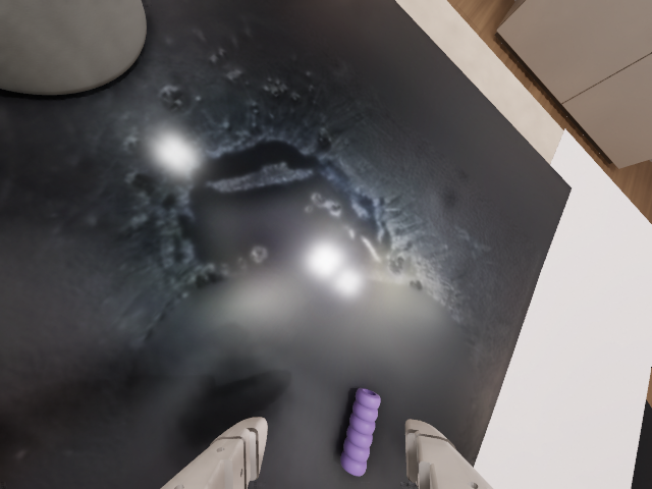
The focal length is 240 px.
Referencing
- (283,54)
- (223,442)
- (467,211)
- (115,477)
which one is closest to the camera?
(223,442)

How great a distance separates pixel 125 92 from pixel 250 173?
72 millimetres

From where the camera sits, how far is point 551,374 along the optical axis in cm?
18.8

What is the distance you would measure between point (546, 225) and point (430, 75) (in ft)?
0.530

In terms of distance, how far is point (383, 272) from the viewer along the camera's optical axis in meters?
0.155

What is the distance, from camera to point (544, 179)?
0.717 ft

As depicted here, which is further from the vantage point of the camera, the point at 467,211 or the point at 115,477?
the point at 467,211

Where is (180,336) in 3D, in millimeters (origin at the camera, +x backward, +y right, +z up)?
(-117, -70, -45)

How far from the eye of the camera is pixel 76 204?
112 mm

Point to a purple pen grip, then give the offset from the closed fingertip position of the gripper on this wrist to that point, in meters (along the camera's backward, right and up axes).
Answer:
[359, 452], offset (-0.053, 0.020, -0.053)

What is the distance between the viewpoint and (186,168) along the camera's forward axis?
5.06 inches

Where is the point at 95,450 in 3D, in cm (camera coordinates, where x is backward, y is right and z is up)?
(-10.2, -9.7, -8.7)

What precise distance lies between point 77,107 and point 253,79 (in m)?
0.088

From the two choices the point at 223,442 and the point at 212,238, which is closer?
the point at 223,442

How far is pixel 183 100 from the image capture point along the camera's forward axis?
133 mm

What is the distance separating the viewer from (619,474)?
19.5 centimetres

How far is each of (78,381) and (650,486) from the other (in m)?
1.143

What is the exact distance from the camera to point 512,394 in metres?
0.173
